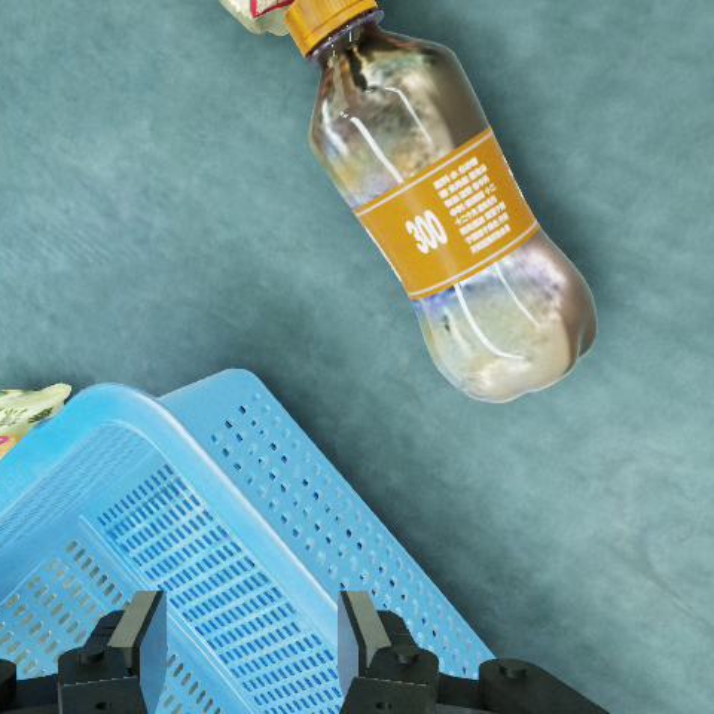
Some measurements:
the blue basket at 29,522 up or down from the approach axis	Down.
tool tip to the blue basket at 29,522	0.292 meters.
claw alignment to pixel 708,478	0.181 meters right, 0.013 meters up.
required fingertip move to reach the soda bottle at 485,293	0.078 meters right, 0.085 meters up, 0.087 meters forward.
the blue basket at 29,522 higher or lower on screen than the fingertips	Higher.
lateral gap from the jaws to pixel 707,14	0.145 meters right.
